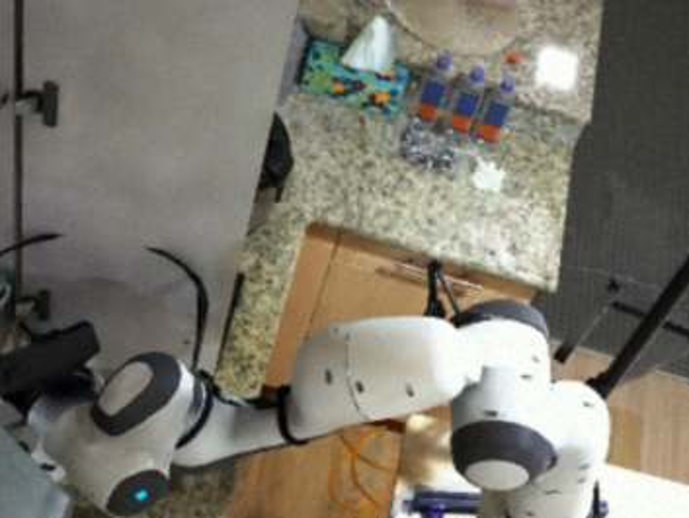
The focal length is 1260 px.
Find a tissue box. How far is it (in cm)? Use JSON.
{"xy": [348, 69], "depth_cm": 286.8}
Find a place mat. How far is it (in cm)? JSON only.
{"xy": [471, 38], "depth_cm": 299.7}
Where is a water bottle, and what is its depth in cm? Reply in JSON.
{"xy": [461, 114], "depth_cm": 290.5}
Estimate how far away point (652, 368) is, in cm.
202.5
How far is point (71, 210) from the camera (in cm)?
144.1
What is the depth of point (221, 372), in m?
2.441
